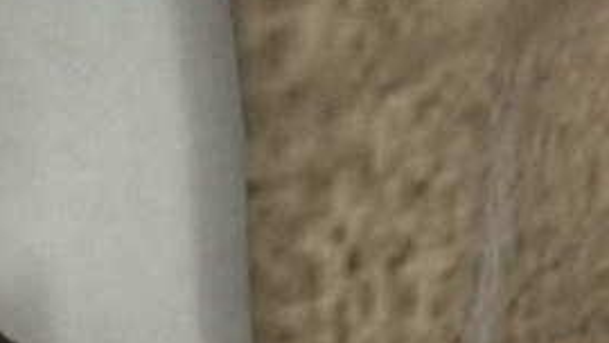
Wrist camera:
Which is closest to the camera between the spot at pixel x=25, y=138 and the spot at pixel x=580, y=285?
A. the spot at pixel x=25, y=138
B. the spot at pixel x=580, y=285

A

Which is closest to the camera between the spot at pixel x=601, y=303 and the spot at pixel x=404, y=177?
A. the spot at pixel x=404, y=177
B. the spot at pixel x=601, y=303

A

Which is closest to the camera between the spot at pixel x=199, y=109 and the spot at pixel x=583, y=269?
A. the spot at pixel x=583, y=269
B. the spot at pixel x=199, y=109

B

Find the depth of the spot at pixel x=603, y=39.
A. 30.3 centimetres
B. 11.6 centimetres
C. 18.7 centimetres
D. 48.9 centimetres

B

Quick check: how far is the spot at pixel x=25, y=138 from the spot at pixel x=199, y=109?
A. 9.7 centimetres
B. 5.2 centimetres
C. 1.5 centimetres
D. 2.8 centimetres

C

what is distance between the spot at pixel x=583, y=269 and the spot at pixel x=601, y=303
Answer in centimetres.

0.7 centimetres

